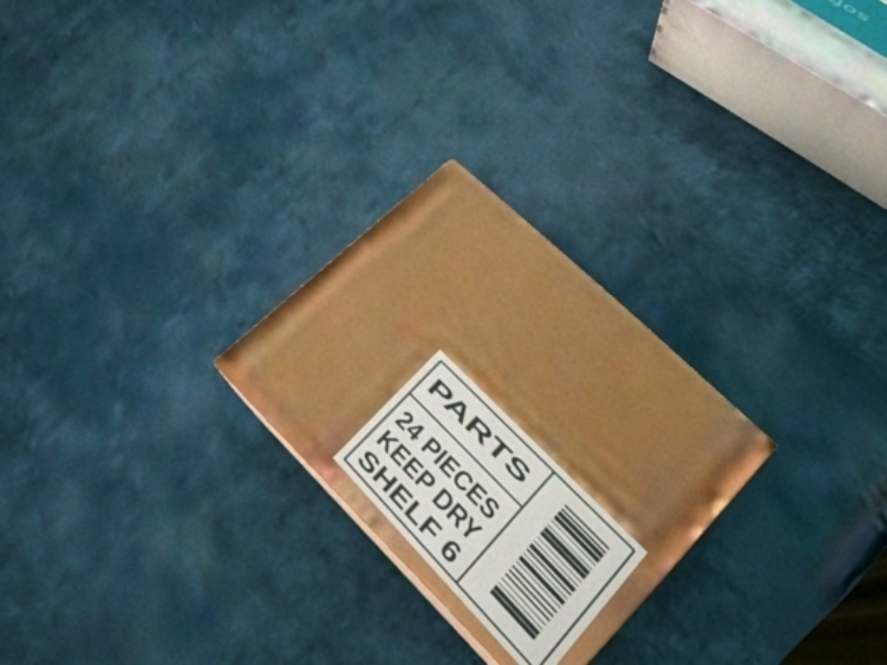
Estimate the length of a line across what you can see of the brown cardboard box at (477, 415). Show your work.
Physical span ≈ 12.1 cm
Edge pixels: (318, 271), (661, 580)
Span in the image = √((661 − 318)² + (580 − 271)²) = 462 px
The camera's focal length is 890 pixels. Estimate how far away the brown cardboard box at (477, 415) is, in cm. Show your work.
Depth = focal length × physical span / span in the image = 890 × 12.1 / 462 = 23.3 cm
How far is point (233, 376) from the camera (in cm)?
23.9
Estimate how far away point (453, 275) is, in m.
0.248
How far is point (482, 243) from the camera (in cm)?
25.1
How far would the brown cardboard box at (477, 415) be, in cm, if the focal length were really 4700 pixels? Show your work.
Depth = focal length × physical span / span in the image = 4700 × 12.1 / 462 = 123.1 cm
